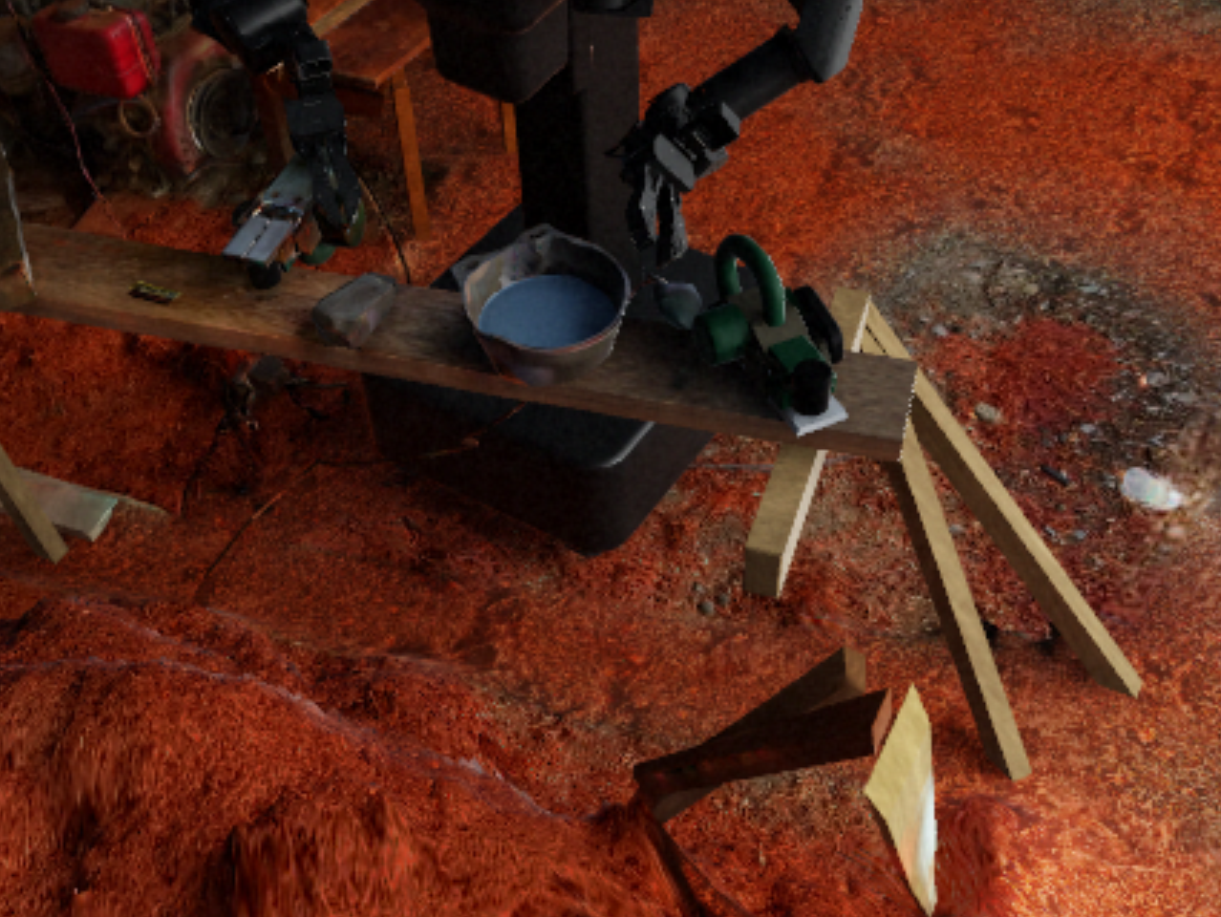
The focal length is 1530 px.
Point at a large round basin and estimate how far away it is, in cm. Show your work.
Location: (566, 302)
Edges: (478, 338), (624, 270)
Span in pixels = sqrt((624 - 478)^2 + (338 - 270)^2) = 161 px
True span ≈ 23.5 cm
Depth = focal length * true span / span in pixels = 1530 * 23.5 / 161 = 223.3 cm
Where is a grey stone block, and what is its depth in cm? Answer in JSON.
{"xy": [351, 305], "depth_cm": 221.6}
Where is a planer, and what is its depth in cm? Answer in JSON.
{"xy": [766, 316], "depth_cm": 206.1}
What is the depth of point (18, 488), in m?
2.858
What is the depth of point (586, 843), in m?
2.196
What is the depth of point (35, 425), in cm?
323.8
